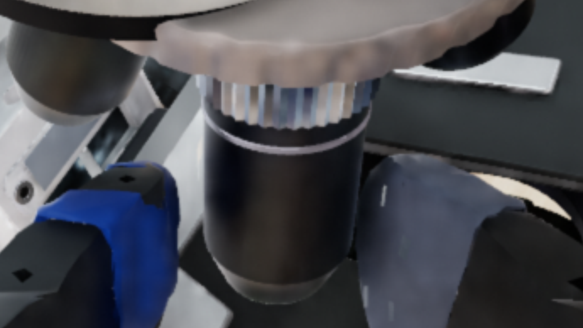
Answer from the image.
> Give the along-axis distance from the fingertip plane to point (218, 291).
1.1cm
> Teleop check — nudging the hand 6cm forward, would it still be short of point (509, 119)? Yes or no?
no
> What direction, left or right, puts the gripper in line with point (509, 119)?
right
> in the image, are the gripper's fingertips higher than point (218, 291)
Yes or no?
yes
